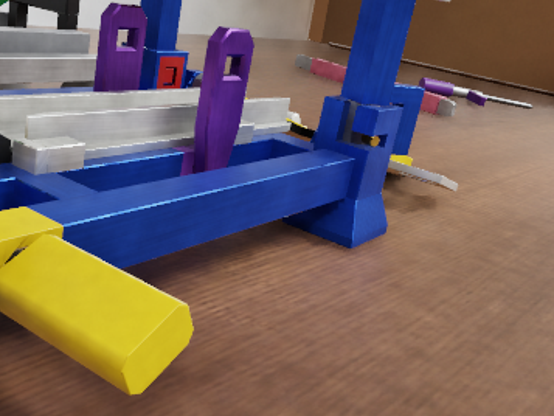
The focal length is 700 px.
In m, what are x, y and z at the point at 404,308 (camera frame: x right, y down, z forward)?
(0.036, 0.028, 0.201)

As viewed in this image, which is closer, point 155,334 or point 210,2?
point 155,334

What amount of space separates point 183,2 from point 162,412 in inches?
31.02

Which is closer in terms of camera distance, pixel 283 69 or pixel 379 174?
pixel 379 174

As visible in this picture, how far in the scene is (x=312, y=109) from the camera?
499 mm

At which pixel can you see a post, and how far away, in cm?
(382,31), 22.7 cm

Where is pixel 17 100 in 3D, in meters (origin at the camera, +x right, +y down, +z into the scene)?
(-0.072, -0.030, 0.187)

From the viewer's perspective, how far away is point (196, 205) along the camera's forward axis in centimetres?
16.6

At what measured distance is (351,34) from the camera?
1085mm

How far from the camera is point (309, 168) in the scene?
0.690 ft

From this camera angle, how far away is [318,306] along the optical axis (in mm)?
191

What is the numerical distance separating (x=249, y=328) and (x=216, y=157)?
2.64 inches

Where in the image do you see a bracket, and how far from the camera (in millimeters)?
[225, 123], 217 millimeters

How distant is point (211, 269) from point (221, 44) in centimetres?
6.5

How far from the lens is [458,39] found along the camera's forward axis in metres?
0.994

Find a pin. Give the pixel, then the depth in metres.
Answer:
[126,311], 0.109 metres

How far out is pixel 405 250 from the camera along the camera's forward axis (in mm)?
249

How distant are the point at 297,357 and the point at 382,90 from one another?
0.108 m

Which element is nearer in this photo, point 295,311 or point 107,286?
point 107,286

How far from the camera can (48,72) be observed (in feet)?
1.095
